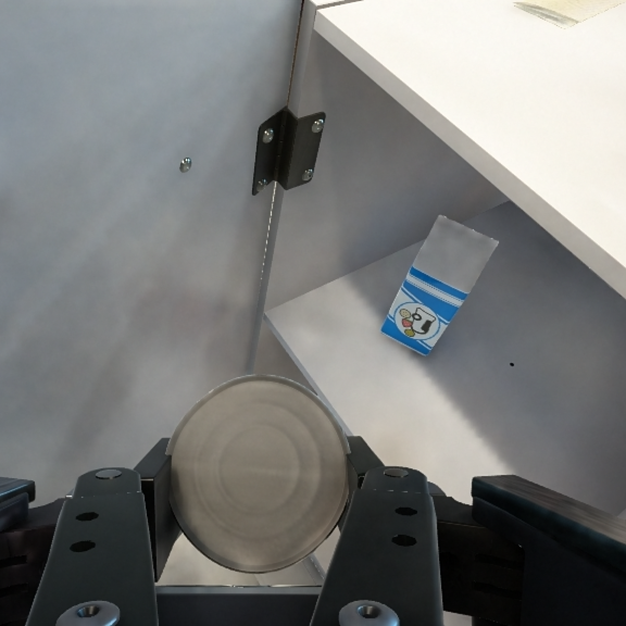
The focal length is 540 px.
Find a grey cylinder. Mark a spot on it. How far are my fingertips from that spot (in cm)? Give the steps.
Where the fingertips would meet: pixel (261, 478), depth ≈ 14.8 cm
Grey cylinder: pixel (228, 443), depth ≈ 12.7 cm
Ahead = object depth - fingertip depth = 12.7 - 14.8 = -2.1 cm
Right of the fingertips ≈ -0.7 cm
Down from the fingertips ≈ -1.5 cm
Total distance = sqrt(ahead^2 + right^2 + down^2) = sqrt((-2.1)^2 + (-0.7)^2 + (-1.5)^2) = 2.7 cm
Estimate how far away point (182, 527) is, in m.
0.12
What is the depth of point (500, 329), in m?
0.41
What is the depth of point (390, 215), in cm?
39.4
